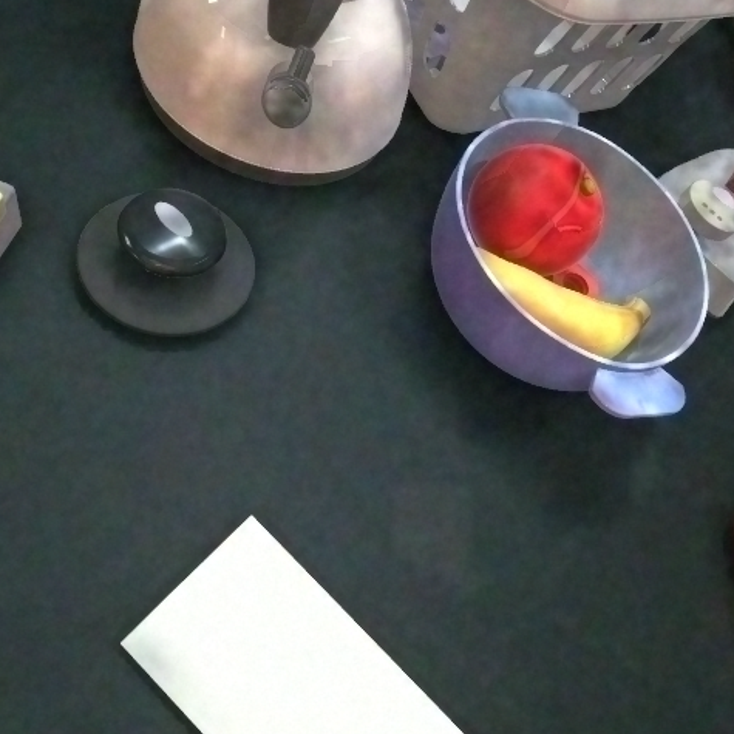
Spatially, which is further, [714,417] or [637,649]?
[714,417]

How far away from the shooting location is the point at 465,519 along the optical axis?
24.7 centimetres

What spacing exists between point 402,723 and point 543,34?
0.266 metres

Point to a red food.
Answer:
(544, 210)

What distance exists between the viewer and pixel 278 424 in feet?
0.783

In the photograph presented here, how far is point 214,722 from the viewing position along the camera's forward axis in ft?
0.625

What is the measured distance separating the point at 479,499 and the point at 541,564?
33 millimetres

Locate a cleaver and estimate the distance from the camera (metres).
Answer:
(260, 689), 0.196 metres

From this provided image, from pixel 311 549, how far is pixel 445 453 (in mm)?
65

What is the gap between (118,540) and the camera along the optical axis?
20.7cm

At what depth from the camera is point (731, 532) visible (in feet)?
0.936

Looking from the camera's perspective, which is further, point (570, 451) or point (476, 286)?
point (570, 451)

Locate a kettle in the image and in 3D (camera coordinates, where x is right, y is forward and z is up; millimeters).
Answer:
[325, 31], at (-16, 239, 126)

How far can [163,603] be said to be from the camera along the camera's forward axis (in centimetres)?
19.8

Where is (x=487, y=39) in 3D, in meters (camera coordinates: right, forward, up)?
(0.052, 0.273, 0.142)

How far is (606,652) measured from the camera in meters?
0.243

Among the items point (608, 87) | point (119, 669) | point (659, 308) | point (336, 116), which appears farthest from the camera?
point (608, 87)

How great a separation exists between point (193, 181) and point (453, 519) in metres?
0.172

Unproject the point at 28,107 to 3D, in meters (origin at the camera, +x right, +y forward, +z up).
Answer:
(-0.135, 0.260, 0.104)

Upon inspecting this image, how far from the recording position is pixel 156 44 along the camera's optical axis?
25.1 cm
